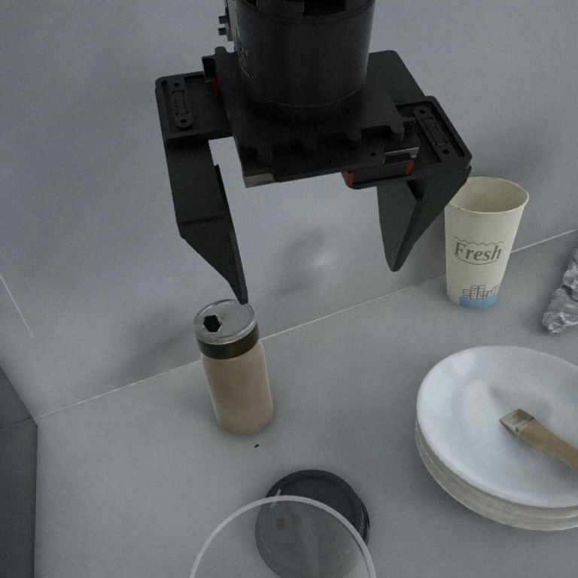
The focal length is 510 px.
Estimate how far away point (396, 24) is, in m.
0.458
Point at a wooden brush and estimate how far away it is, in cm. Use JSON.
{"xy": [548, 442], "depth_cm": 39.2}
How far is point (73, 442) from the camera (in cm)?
50.2
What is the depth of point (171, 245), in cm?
48.7
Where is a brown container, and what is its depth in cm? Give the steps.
Pixel: (231, 402)
Edge pixels: (210, 396), (268, 383)
Span in pixels = √((268 − 210)² + (396 − 383)²) = 59 px
Actual span ≈ 5.4 cm
Depth = focal length × actual span ÷ span in pixels = 510 × 5.4 ÷ 59 = 46.7 cm
